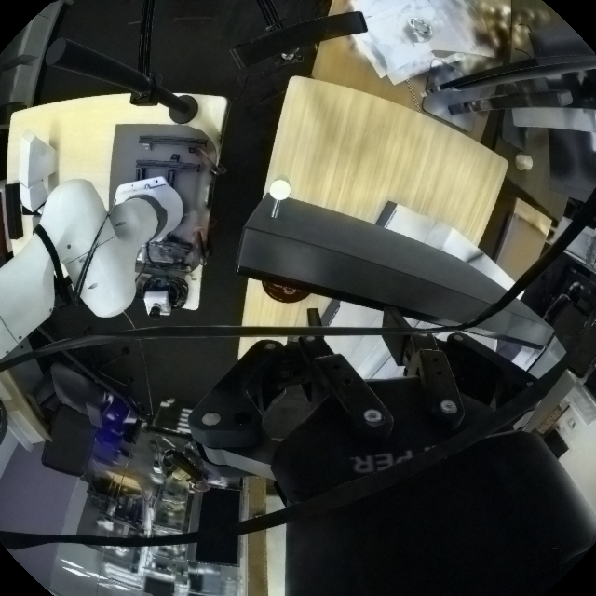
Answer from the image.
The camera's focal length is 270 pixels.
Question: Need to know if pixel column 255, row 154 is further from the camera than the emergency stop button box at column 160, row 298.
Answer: Yes

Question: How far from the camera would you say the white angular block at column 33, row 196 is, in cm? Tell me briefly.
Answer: 47.8 cm, roughly.

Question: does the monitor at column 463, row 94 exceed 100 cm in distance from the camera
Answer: No

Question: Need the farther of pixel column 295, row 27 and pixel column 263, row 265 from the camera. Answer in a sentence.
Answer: Pixel column 295, row 27 sits farther back.

